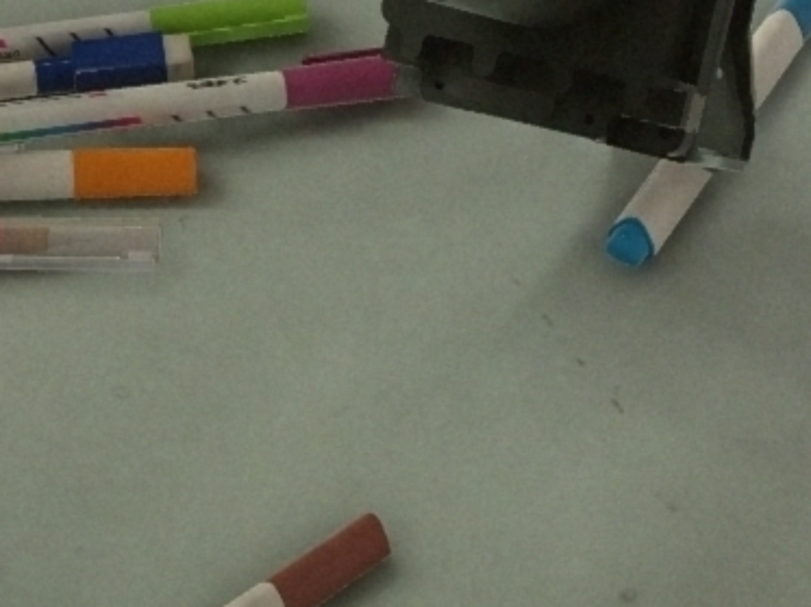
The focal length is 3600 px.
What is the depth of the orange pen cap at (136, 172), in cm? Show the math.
True size ≈ 3.0 cm
Edge pixels: (74, 172), (195, 172)
Apparent size = 195 - 74 = 121 px
Distance from the camera = focal length × true size / apparent size = 3600 × 3.0 / 121 = 89.3 cm
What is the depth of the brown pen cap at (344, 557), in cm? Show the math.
True size ≈ 2.9 cm
Edge pixels: (283, 598), (384, 531)
Apparent size = √((384 - 283)² + (598 - 531)²) = 121 px
Distance from the camera = focal length × true size / apparent size = 3600 × 2.9 / 121 = 86.3 cm
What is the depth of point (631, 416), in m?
0.870
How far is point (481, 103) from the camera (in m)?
0.840
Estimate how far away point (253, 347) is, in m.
0.877
